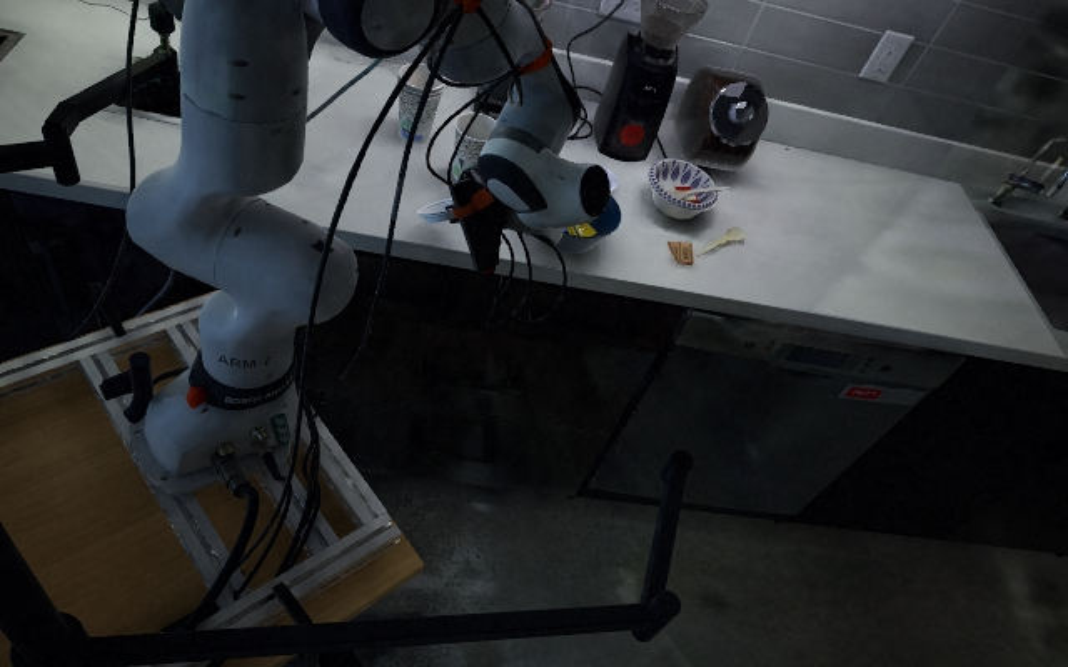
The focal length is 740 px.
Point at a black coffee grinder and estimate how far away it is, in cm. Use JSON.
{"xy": [641, 72], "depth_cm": 148.1}
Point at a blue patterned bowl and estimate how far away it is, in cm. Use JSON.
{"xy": [668, 170], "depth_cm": 154.9}
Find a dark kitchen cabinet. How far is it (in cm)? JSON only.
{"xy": [466, 382], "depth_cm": 154.9}
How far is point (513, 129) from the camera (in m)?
0.956
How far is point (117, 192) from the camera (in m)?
1.207
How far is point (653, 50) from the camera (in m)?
1.468
